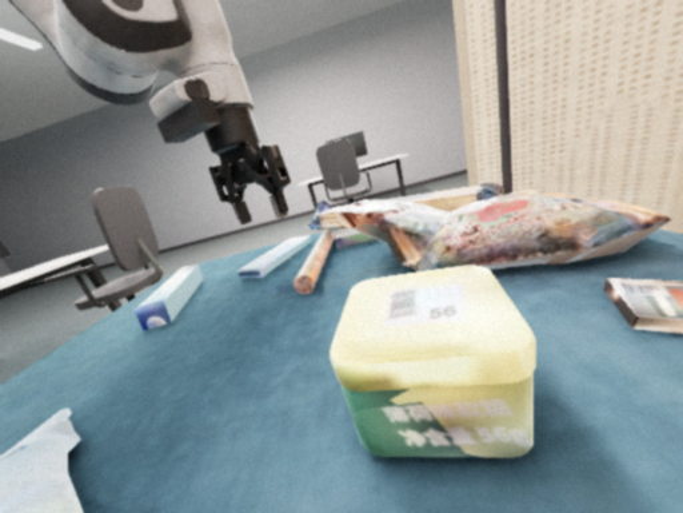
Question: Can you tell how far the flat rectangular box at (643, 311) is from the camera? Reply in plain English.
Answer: That's 14.4 cm.

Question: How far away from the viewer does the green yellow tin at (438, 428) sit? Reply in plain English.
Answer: Roughly 10.4 cm from the viewpoint.

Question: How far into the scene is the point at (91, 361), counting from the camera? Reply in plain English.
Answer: It's roughly 28.4 cm from the lens.

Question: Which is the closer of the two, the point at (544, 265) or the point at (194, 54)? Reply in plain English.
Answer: The closer one is the point at (544, 265).

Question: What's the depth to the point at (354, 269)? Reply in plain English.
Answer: It's roughly 32.9 cm from the lens.

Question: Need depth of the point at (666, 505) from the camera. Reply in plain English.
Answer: Roughly 8.4 cm from the viewpoint.

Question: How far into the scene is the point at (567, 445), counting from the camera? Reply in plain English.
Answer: About 10.5 cm.

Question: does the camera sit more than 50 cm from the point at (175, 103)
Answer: nope

